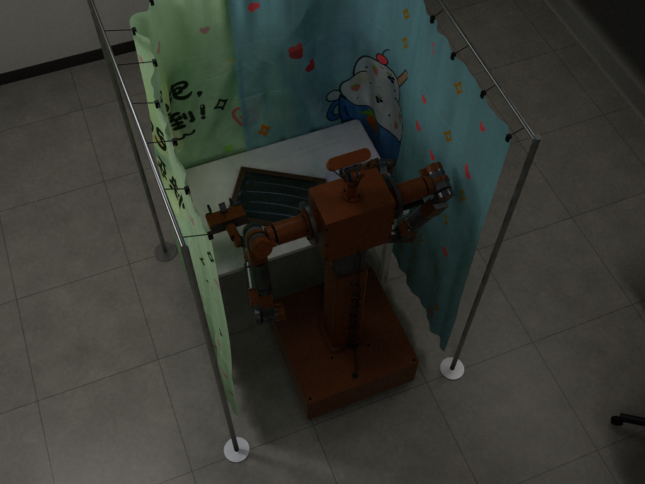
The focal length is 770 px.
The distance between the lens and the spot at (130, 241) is four hundred twenty-four centimetres.
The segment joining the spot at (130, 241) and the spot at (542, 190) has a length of two hundred thirty-six centimetres.
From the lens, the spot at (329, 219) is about two hundred sixty-nine centimetres away.
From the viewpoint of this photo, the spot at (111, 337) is three hundred ninety-two centimetres away.
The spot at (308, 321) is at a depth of three hundred sixty-nine centimetres.
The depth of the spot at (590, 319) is four hundred one centimetres.
